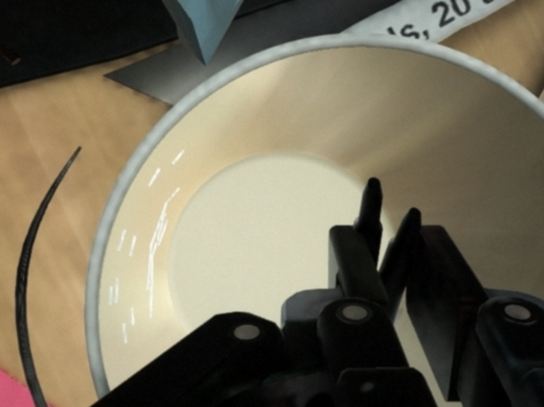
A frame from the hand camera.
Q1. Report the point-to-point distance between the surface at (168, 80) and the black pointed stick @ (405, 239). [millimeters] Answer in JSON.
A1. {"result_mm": 114}

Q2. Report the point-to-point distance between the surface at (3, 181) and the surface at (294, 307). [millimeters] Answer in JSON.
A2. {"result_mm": 140}

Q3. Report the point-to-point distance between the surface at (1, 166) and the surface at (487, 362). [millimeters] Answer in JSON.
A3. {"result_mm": 173}

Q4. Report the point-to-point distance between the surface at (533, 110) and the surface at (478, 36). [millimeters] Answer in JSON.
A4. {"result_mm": 131}

